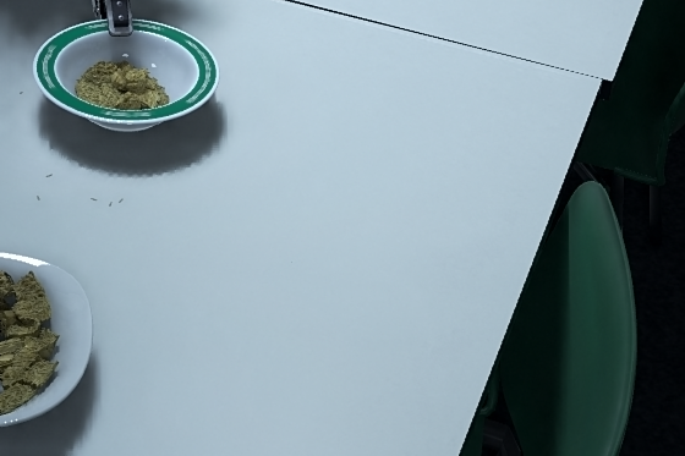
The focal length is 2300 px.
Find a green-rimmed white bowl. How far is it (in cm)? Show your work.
Pixel: (171, 64)
Edge pixels: (33, 75), (219, 75)
Span in pixels = 219 − 33 = 186 px
Real span ≈ 16.7 cm
Distance = focal length × real span ÷ span in pixels = 2300 × 16.7 ÷ 186 = 206.5 cm
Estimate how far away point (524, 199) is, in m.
2.125
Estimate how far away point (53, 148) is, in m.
2.074
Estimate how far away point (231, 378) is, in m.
1.866
